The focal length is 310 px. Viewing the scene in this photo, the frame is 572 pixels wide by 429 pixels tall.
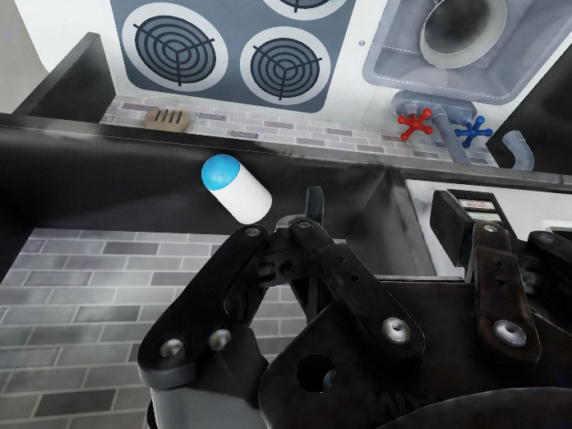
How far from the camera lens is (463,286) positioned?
0.09m

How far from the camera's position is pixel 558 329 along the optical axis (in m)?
0.08

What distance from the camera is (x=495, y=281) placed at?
0.09m

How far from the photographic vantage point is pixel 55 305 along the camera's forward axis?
29.7 cm

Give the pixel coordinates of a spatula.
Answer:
(185,116)

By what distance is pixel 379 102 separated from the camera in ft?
1.41

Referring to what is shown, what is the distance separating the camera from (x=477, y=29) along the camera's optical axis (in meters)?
0.39

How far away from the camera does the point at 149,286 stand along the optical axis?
31.2cm

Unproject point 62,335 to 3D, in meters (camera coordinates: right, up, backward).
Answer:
(-0.161, -0.083, -0.288)

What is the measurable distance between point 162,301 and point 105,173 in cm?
11.8

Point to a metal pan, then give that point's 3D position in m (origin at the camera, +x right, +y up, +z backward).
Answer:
(446, 44), at (0.253, 0.263, -0.409)

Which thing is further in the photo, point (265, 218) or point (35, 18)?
point (35, 18)

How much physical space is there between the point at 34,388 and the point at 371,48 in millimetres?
433

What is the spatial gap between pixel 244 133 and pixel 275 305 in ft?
0.74

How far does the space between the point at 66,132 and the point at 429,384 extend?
0.25 metres

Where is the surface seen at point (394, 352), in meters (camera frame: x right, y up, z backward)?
(0.024, -0.027, -0.070)

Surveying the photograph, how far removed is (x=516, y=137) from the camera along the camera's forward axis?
34.3cm

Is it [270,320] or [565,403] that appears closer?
[565,403]

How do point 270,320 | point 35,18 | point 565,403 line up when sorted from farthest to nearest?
point 35,18
point 270,320
point 565,403
